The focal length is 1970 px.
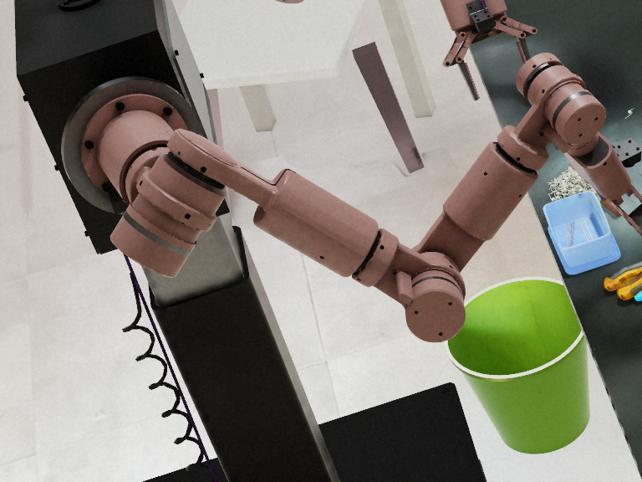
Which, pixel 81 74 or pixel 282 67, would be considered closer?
pixel 81 74

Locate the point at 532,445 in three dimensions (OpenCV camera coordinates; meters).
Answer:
(0.379, 0.366, 3.511)

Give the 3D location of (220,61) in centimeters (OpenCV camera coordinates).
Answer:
(-20.9, -37.2, 408.8)

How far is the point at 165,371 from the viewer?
2792 mm

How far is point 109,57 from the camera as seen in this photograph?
2.343m

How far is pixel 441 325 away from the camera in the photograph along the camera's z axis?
2.149 m

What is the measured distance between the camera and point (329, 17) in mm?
4098

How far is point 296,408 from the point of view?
9.146ft

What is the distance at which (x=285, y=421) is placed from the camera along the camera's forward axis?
2794 millimetres

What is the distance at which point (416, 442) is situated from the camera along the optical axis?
3.165 meters

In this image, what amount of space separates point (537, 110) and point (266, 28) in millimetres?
2040

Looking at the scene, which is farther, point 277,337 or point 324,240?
point 277,337

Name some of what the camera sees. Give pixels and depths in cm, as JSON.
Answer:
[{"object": "blue tub", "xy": [589, 206], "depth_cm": 265.4}]

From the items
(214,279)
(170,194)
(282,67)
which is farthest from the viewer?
(282,67)

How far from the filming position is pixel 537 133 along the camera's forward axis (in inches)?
85.73

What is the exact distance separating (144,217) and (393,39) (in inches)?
91.64

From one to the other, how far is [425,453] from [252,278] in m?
0.601
